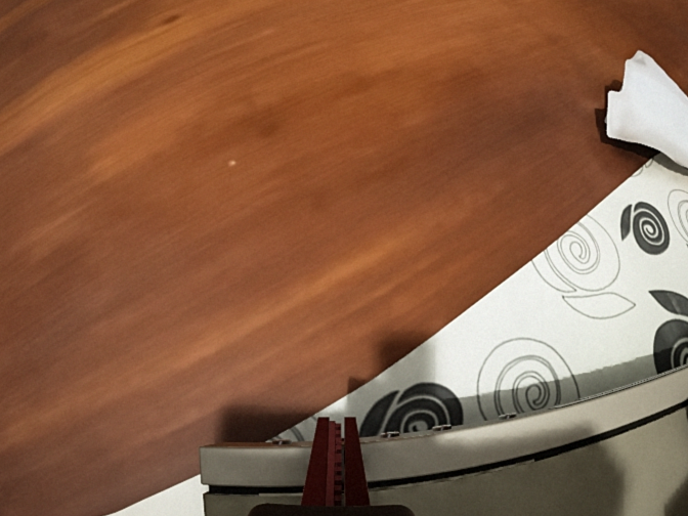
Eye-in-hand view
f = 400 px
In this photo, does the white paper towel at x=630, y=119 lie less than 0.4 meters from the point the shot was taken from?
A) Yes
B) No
A
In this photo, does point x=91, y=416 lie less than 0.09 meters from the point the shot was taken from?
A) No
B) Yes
A
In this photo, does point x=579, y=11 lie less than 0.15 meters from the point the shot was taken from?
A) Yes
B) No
B
